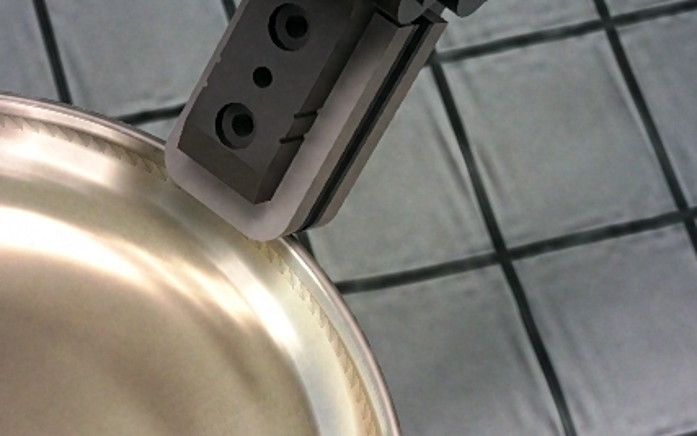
pixel (648,335) depth estimate ... 513 mm.
depth gap pixel (84,7) vs pixel (418,26) ... 174 mm.
pixel (508,363) z distance from camera ... 509 mm.
